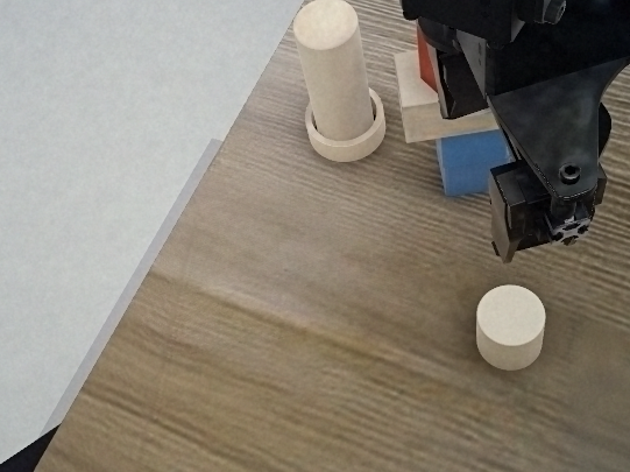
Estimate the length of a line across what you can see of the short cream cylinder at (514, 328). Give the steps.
True size ≈ 2.8 cm
Endpoints: (476, 328), (543, 328)
Size in the image = 543 - 476 = 67 px
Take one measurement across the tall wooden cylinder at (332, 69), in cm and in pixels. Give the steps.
True size ≈ 2.9 cm
Endpoints: (304, 75), (364, 63)
Size in the image = √((364 - 304)² + (75 - 63)²) = 61 px
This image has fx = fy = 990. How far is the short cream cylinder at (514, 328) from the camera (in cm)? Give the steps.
Distance from the camera = focal length × true size / size in the image = 990 × 2.8 / 67 = 41.4 cm
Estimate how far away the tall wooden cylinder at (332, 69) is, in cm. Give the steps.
Distance from the camera = focal length × true size / size in the image = 990 × 2.9 / 61 = 47.1 cm
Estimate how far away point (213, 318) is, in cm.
48.6
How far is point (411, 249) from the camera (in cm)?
48.1
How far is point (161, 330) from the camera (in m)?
0.489
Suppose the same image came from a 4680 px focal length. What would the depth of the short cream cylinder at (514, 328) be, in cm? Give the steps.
Distance from the camera = focal length × true size / size in the image = 4680 × 2.8 / 67 = 195.6 cm
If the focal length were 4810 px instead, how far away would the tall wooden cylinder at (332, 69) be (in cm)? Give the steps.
Distance from the camera = focal length × true size / size in the image = 4810 × 2.9 / 61 = 228.7 cm
